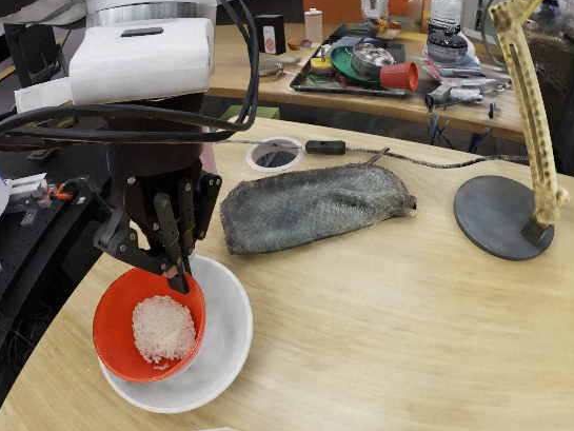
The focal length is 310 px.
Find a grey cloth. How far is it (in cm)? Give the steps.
Position in the image: (280, 226)
Edge pixels: (222, 225), (402, 182)
Size in pixels = sqrt((402 - 222)^2 + (225 - 182)^2) = 185 px
Actual size ≈ 23.1 cm
Depth = focal length * actual size / size in pixels = 310 * 23.1 / 185 = 38.7 cm
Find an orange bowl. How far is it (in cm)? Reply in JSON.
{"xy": [116, 343], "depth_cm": 20.3}
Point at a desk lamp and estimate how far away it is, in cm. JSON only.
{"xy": [532, 217], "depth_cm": 31.5}
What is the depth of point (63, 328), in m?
0.243
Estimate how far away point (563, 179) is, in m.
0.423
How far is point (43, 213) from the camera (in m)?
0.368
